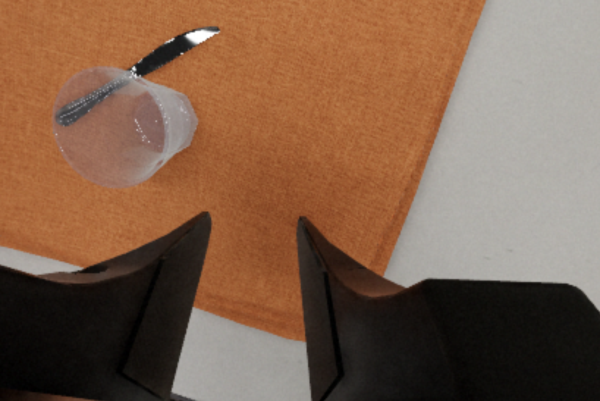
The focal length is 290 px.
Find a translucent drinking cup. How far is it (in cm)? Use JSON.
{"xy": [107, 115], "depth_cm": 24.6}
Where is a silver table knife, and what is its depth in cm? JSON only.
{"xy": [156, 58], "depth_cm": 27.2}
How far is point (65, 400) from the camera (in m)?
0.03
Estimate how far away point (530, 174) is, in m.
0.28
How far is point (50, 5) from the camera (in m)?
0.27
